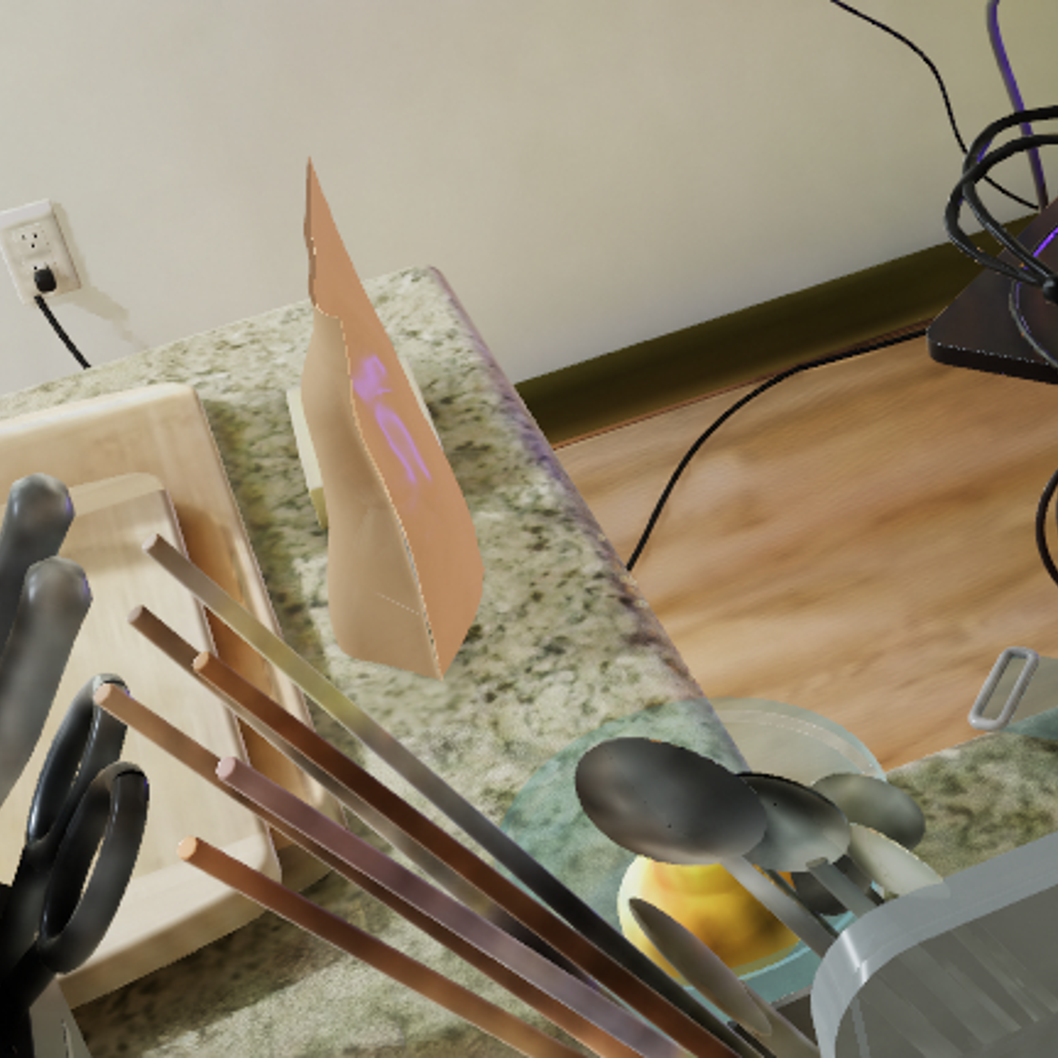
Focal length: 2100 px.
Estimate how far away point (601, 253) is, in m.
2.617
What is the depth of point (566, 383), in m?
2.688
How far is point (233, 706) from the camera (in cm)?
48.5
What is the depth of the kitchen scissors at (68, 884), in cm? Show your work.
True size ≈ 9.8 cm
Edges: (38, 998), (124, 680)
Apparent size = √((124 − 38)² + (998 − 680)²) = 329 px
Depth = focal length × true size / apparent size = 2100 × 9.8 / 329 = 62.6 cm
